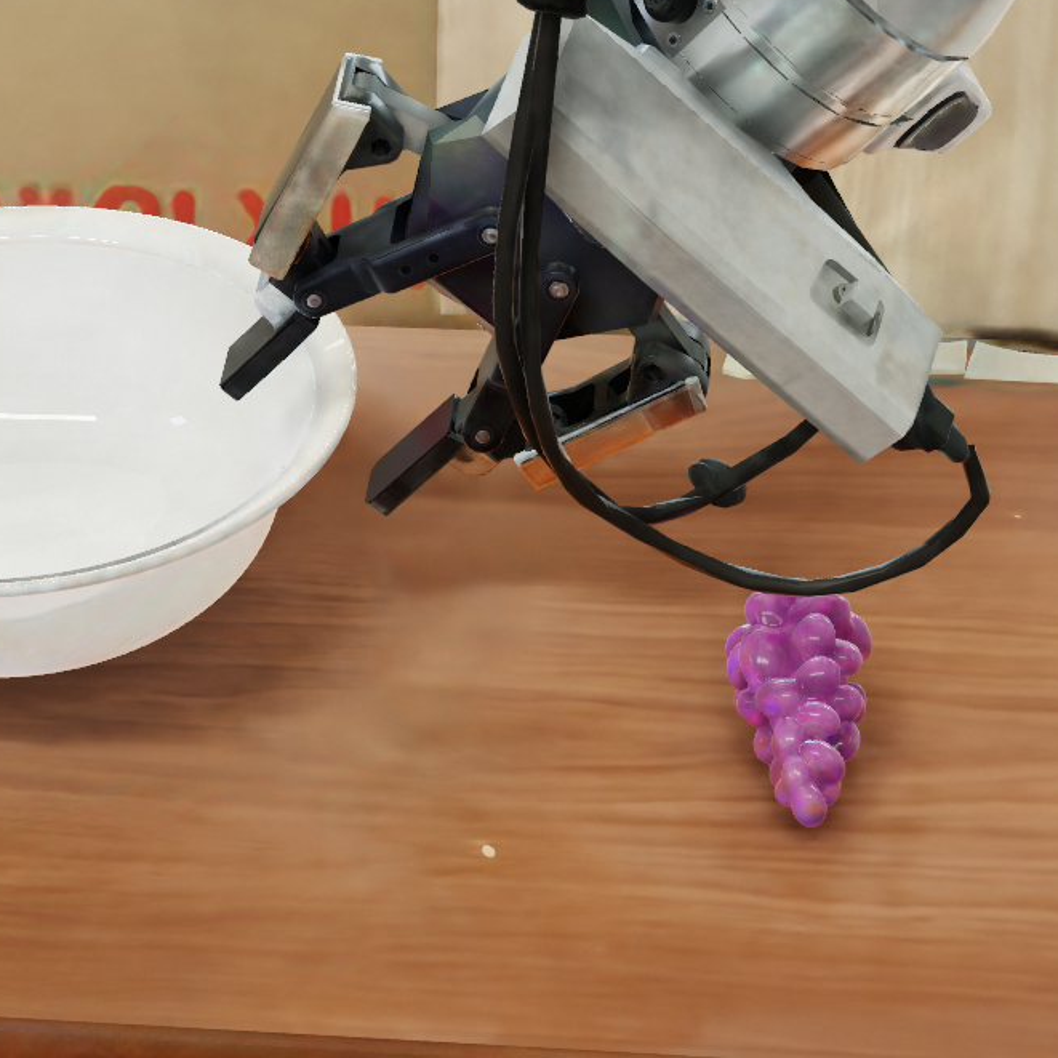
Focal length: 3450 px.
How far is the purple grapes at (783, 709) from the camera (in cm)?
96.3
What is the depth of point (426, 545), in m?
1.063
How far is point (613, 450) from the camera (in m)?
0.978
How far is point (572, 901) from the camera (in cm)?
92.8
